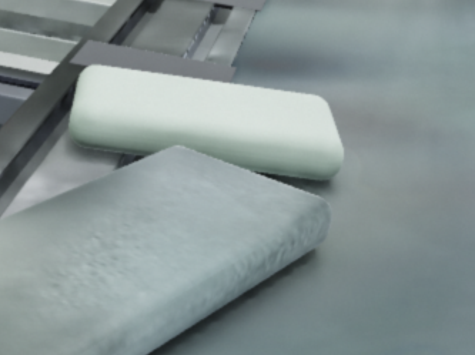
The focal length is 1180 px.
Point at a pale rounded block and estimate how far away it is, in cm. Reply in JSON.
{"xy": [236, 137], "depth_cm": 35.3}
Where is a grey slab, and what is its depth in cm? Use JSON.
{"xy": [133, 260], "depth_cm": 26.8}
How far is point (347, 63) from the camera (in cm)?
47.4
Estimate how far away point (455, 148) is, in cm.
40.3
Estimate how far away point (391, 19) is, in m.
0.54
